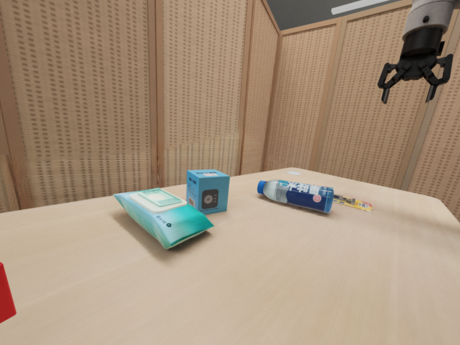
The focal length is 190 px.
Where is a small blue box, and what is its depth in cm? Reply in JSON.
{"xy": [205, 182], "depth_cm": 37.8}
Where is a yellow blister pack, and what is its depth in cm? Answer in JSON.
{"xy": [358, 205], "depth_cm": 57.8}
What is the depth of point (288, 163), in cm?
163.2
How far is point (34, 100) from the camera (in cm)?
69.7
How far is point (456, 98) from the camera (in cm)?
97.5
